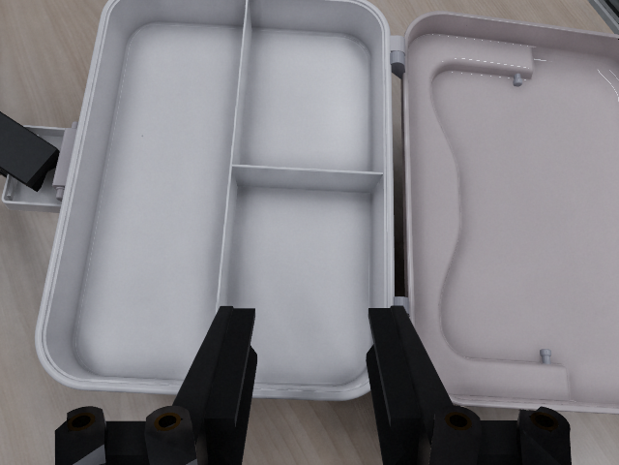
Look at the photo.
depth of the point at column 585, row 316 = 11.1 in
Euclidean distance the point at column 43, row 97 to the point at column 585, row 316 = 16.1 in
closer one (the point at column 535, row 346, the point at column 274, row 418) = The point at column 535, row 346
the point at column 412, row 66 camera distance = 12.1 in
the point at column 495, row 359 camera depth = 10.4 in
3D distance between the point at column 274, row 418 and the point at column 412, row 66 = 9.2 in
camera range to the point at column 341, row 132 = 11.6 in
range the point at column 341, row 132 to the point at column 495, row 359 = 5.7 in
